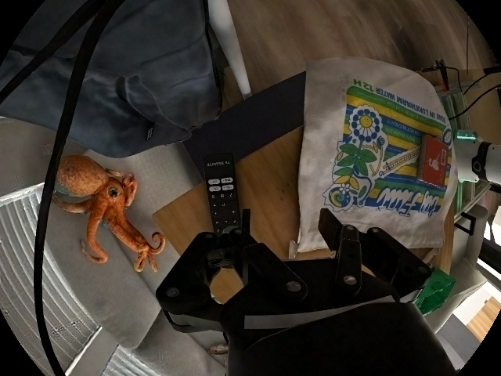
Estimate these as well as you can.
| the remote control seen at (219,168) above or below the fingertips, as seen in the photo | above |
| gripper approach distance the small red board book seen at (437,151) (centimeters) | 5.4 |
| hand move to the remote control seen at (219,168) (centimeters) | left 6.8 / up 2.9 / forward 6.4 |
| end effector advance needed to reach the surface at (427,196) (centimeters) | 6.2 |
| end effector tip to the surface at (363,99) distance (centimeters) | 18.7 |
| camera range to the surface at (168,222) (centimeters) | 25.7 |
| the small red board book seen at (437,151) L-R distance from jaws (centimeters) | right 26.6 |
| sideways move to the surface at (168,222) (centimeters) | left 15.0 |
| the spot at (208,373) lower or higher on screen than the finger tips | lower |
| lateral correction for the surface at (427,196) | right |
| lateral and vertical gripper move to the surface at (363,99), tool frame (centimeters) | right 11.7 / up 12.4 |
